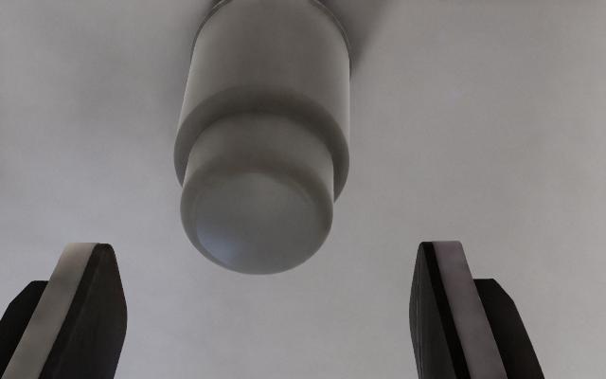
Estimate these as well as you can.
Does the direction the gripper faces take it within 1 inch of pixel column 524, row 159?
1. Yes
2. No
2

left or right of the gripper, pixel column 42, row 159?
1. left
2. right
1

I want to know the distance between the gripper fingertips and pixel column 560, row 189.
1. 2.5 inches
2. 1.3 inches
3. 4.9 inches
3

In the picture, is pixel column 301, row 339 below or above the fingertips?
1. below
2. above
1

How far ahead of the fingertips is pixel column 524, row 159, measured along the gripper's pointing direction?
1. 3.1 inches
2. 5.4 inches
1

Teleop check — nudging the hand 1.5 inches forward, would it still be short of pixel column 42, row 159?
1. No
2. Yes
2

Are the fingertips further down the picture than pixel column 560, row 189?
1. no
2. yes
2

